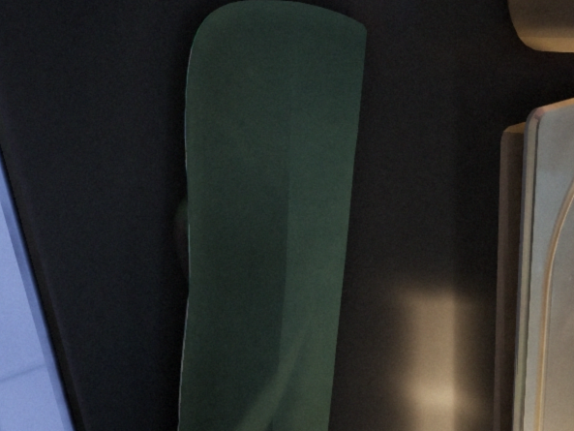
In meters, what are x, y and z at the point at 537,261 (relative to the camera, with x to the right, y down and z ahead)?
(0.126, 0.024, 0.297)

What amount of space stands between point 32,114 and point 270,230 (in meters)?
0.089

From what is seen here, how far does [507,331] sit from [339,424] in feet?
0.376

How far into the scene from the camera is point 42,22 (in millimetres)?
167

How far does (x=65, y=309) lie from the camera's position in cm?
18.7

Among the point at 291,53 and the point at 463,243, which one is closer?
the point at 291,53

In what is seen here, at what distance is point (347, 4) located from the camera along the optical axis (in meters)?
0.228

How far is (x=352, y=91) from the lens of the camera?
228 millimetres

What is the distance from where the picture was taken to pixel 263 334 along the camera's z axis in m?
0.219

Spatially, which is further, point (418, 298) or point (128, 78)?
point (418, 298)

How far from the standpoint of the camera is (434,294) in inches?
11.56

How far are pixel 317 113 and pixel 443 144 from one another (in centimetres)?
8.4

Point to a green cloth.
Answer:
(263, 372)

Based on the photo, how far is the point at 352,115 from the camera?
0.757 feet

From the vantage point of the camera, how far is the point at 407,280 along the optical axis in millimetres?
280

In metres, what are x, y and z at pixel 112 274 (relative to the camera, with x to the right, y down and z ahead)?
(-0.060, 0.020, 0.195)

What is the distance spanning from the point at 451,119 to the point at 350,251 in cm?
7.9

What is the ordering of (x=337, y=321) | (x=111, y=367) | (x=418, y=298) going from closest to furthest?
1. (x=111, y=367)
2. (x=337, y=321)
3. (x=418, y=298)
